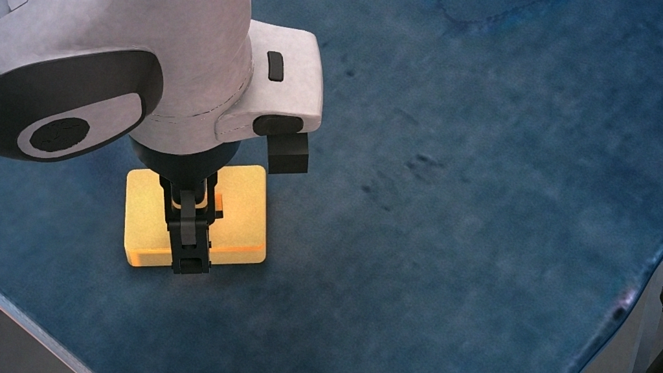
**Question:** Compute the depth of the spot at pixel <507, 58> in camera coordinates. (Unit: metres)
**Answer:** approx. 1.102 m

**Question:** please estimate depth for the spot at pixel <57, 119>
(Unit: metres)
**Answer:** approx. 0.710 m

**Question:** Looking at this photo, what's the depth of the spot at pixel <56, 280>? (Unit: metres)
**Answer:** approx. 0.998 m

